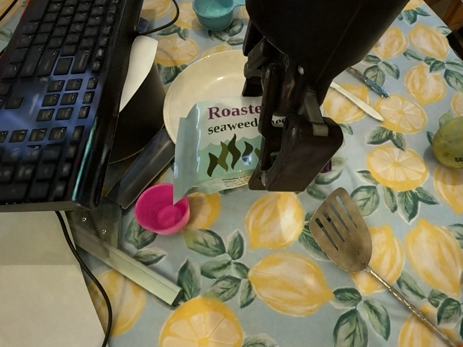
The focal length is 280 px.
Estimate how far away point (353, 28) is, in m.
0.126
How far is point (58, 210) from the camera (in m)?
0.251
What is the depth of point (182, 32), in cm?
48.7
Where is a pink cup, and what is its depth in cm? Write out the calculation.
Pixel: (157, 213)
Opposite edges: (143, 193), (183, 227)
Span in pixels = sqrt((183 - 143)**2 + (227 - 193)**2) = 52 px
Real span ~ 6.0 cm
Distance from the camera = focal length * real span / span in pixels = 280 * 6.0 / 52 = 32.3 cm
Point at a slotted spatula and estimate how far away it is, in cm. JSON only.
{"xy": [351, 253], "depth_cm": 32.1}
